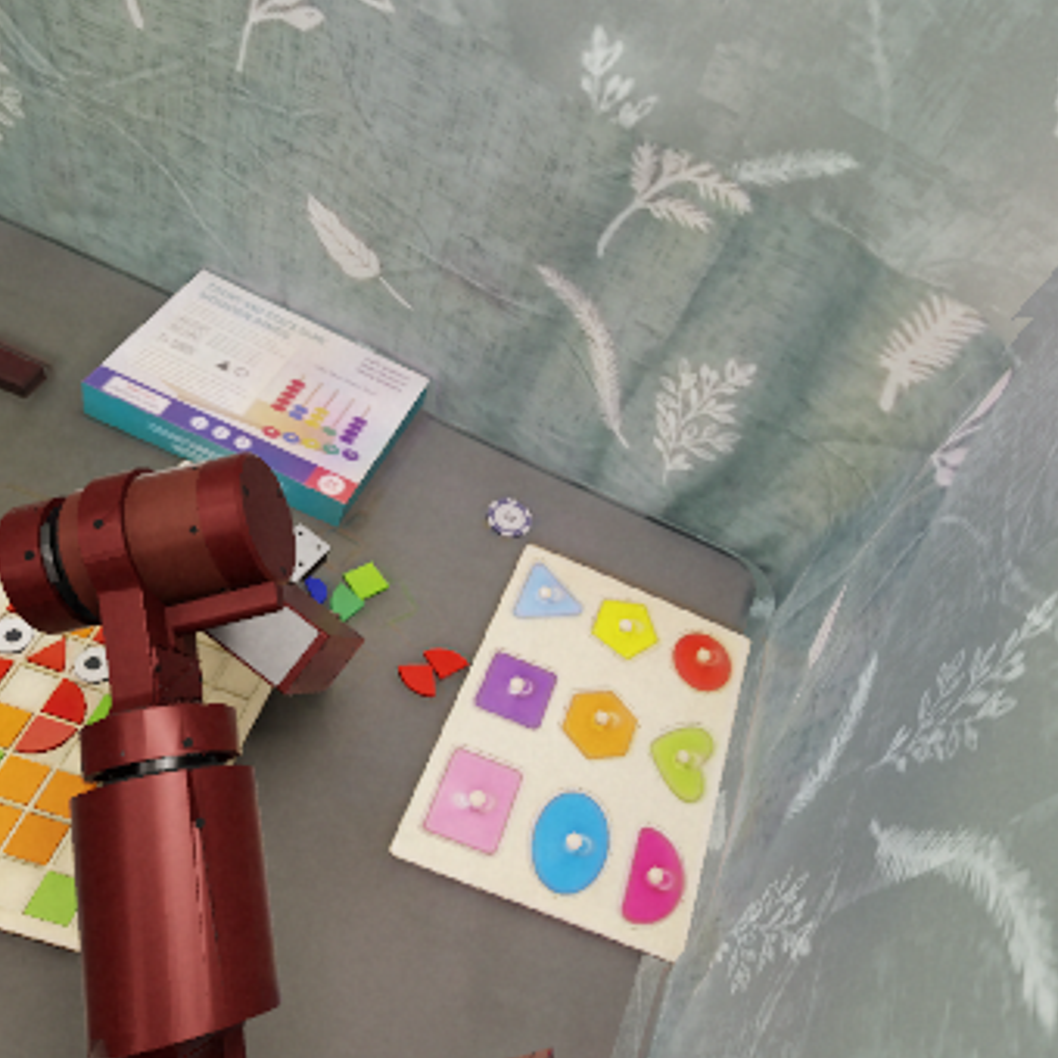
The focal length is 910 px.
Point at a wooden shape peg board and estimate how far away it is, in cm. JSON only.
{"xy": [633, 788], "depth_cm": 71.3}
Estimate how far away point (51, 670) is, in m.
0.615
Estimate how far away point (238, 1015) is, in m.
0.326
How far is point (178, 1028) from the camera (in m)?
0.315
